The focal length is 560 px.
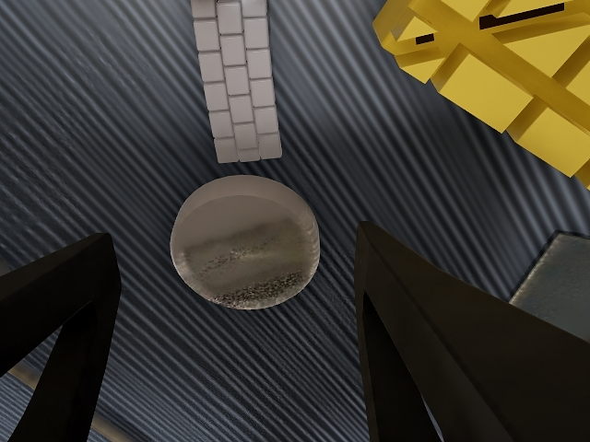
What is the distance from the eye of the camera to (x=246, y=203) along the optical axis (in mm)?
113

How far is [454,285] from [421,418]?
3.1 centimetres

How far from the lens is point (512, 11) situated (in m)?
0.081

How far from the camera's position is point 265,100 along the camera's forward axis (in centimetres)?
10.6

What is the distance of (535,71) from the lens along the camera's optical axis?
0.301ft

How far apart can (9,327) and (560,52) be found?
0.087m

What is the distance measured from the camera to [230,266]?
12.1cm

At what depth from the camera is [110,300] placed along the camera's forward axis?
110mm

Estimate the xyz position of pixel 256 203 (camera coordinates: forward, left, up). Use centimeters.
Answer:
(11.3, 0.8, 0.3)

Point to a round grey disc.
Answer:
[240,238]

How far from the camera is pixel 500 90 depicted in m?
0.087

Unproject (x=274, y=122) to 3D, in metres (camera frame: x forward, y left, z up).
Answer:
(0.108, 0.004, 0.019)

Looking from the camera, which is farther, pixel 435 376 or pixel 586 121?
pixel 586 121

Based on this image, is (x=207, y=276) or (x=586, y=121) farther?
(x=207, y=276)

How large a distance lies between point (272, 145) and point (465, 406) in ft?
0.237

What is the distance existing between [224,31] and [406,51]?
32 mm

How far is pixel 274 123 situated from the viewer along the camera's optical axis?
108 millimetres

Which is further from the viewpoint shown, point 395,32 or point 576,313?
point 576,313
